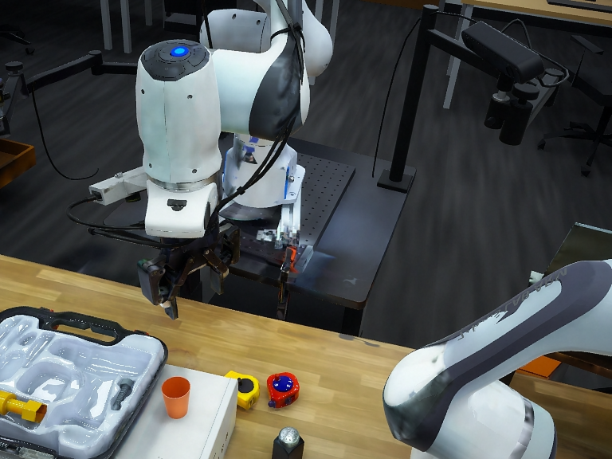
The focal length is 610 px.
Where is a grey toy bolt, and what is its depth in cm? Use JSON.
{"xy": [126, 382], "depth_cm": 85.3}
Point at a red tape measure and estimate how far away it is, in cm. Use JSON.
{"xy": [284, 392], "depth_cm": 104.8}
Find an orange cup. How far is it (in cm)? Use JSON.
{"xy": [174, 392], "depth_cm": 89.2}
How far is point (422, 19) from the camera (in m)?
1.341
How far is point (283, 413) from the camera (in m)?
1.045
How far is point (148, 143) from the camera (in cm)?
65.0
